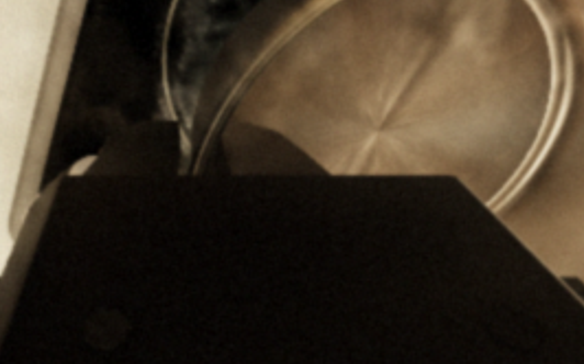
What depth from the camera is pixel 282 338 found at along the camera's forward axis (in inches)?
0.79

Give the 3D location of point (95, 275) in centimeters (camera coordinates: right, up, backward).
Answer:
(-0.9, -0.4, -2.1)

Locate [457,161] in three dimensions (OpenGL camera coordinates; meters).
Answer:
(0.037, 0.007, -0.133)

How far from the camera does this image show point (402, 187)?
0.03 m

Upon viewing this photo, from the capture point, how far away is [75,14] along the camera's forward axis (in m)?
0.12

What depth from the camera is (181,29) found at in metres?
0.13

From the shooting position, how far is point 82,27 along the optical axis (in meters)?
0.12

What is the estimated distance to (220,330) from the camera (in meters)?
0.02

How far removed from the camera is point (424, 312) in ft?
0.07

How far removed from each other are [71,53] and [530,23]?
11.1cm

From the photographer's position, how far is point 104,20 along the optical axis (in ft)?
0.39

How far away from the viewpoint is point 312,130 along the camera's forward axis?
11.7 centimetres

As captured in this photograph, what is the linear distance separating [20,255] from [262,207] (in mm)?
13

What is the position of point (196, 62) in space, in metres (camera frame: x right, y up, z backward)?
(-0.029, 0.035, -0.134)
